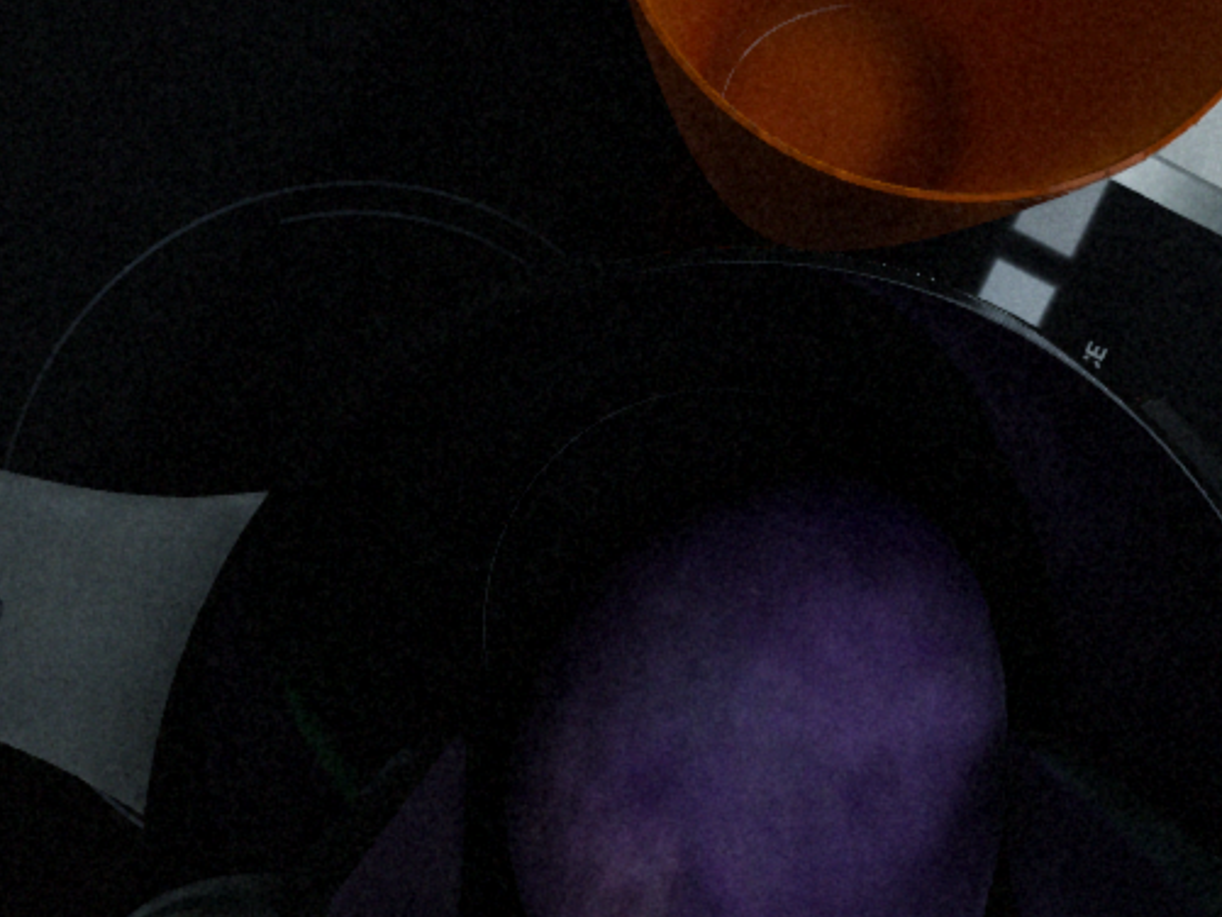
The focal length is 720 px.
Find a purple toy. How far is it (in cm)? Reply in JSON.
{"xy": [774, 893], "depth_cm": 8.0}
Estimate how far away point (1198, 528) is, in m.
0.075
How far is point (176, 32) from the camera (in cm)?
15.8
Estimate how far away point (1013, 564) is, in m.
0.123
